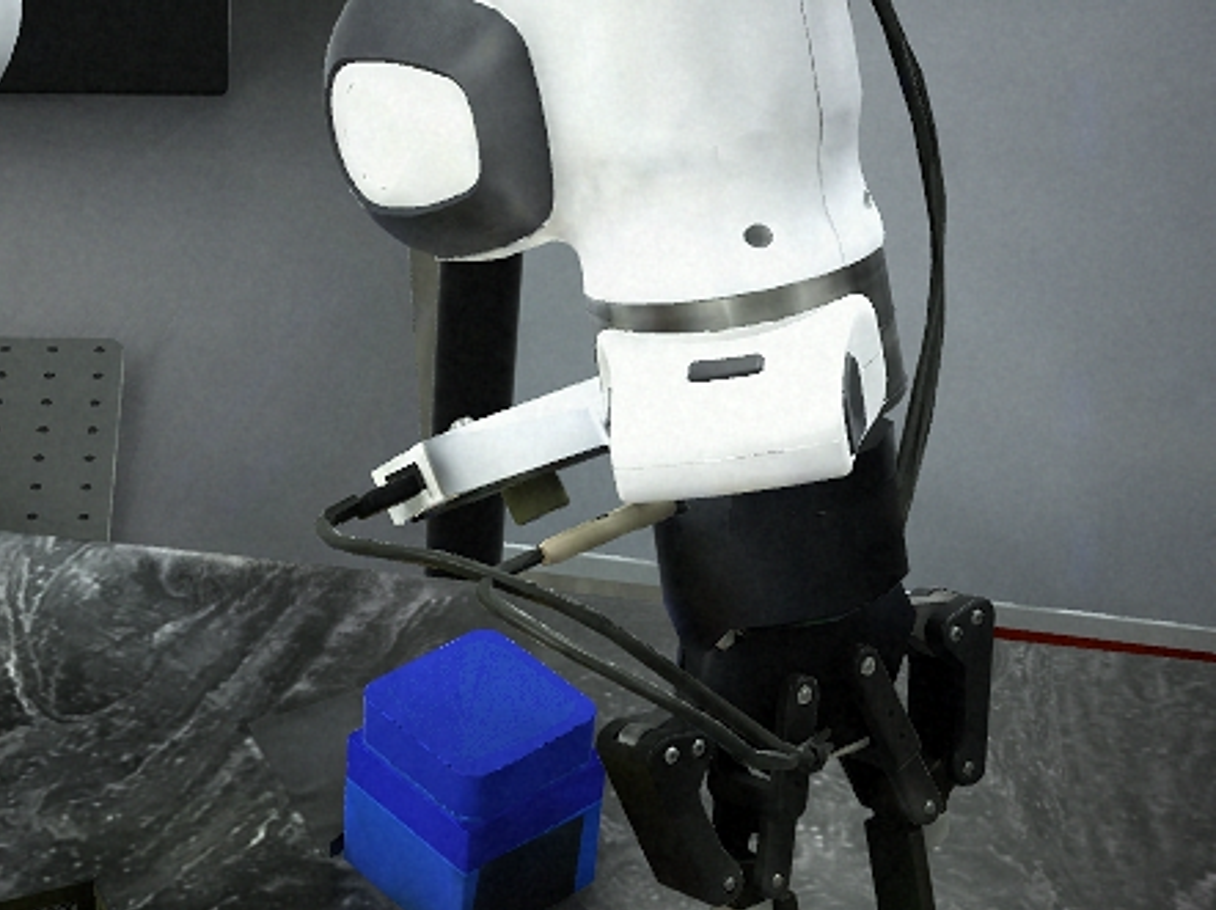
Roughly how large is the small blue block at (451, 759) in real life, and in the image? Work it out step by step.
Actual size ~ 7.8 cm
Opposite edges: (377, 801), (577, 690)
Apparent size = sqrt((577 - 377)**2 + (801 - 690)**2) = 229 px
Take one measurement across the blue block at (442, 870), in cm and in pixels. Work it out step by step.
Actual size ~ 8.4 cm
Opposite edges: (347, 862), (588, 883)
Apparent size = sqrt((588 - 347)**2 + (883 - 862)**2) = 242 px
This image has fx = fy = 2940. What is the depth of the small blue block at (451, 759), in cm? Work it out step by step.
Distance from the camera = focal length * actual size / apparent size = 2940 * 7.8 / 229 = 100.1 cm
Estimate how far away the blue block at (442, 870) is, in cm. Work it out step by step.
Distance from the camera = focal length * actual size / apparent size = 2940 * 8.4 / 242 = 102.0 cm
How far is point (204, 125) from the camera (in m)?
1.813
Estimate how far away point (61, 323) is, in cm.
162.4
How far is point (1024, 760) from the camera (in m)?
1.087
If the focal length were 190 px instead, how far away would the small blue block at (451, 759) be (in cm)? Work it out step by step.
Distance from the camera = focal length * actual size / apparent size = 190 * 7.8 / 229 = 6.5 cm
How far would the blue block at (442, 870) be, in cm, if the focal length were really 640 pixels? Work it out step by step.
Distance from the camera = focal length * actual size / apparent size = 640 * 8.4 / 242 = 22.2 cm
